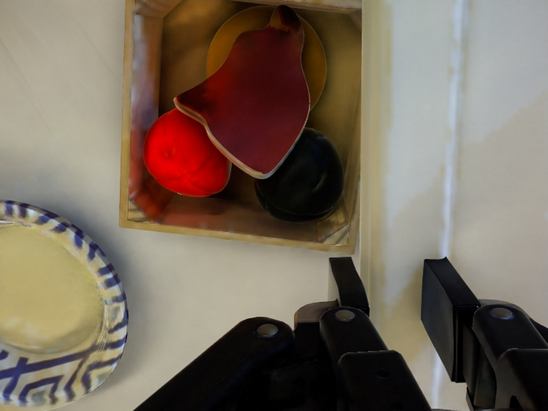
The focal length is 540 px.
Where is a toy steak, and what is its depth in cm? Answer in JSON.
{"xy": [255, 71], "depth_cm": 28.6}
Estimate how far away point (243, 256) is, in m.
0.37
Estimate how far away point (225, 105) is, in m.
0.28
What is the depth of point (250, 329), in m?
0.12
